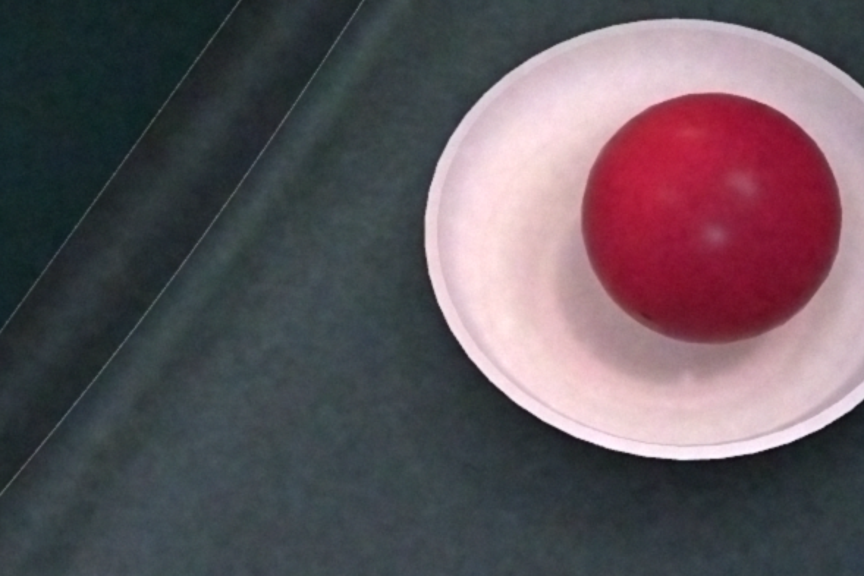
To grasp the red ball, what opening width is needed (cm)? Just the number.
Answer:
5
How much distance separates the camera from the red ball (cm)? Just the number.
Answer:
26
